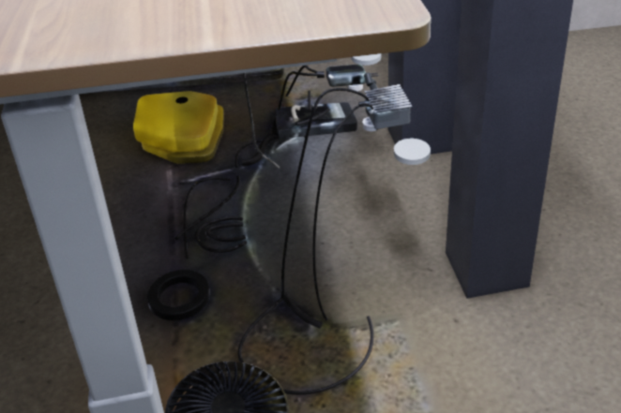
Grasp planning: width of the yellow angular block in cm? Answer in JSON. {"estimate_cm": 24}
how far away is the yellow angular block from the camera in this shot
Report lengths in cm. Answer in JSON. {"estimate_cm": 205}
